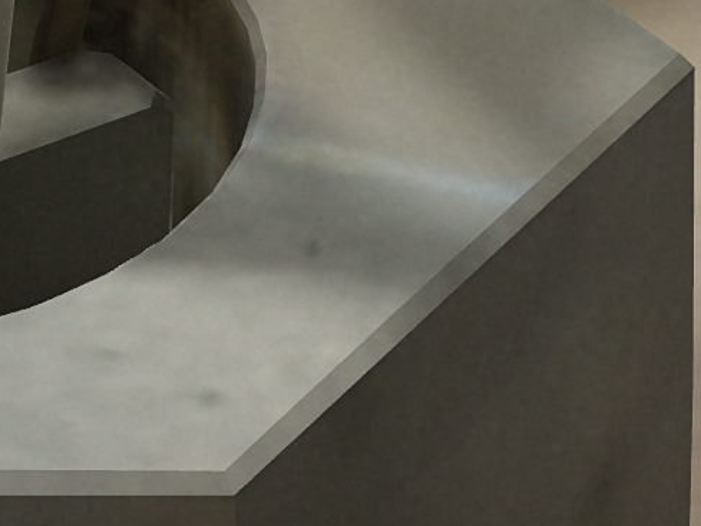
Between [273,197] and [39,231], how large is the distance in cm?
4.5

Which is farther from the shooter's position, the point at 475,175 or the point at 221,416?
the point at 475,175

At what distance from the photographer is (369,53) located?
0.50 meters

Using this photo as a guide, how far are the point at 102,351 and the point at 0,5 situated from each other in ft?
0.11

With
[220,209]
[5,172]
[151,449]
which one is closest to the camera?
[151,449]

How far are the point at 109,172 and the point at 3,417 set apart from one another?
73 millimetres

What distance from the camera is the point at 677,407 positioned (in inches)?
20.57

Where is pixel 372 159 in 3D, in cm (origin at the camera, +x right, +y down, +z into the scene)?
(0.2, -1.0, 48.2)

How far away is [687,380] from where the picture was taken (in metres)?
0.52

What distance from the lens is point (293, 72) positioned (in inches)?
19.45

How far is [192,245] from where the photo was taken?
469 mm

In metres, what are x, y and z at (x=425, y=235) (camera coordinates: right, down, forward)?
(0.007, -0.003, 0.471)

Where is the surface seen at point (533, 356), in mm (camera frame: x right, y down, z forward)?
(17, 9, 486)

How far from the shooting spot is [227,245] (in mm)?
469

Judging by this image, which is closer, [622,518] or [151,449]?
[151,449]

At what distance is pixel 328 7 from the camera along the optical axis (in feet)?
1.65

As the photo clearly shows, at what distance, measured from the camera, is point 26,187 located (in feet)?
1.67

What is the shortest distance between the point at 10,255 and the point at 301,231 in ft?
0.17

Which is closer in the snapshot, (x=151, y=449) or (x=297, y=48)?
(x=151, y=449)

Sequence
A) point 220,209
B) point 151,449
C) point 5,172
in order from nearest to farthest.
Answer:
point 151,449
point 220,209
point 5,172

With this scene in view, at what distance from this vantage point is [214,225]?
472 millimetres

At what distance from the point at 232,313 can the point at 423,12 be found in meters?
0.06
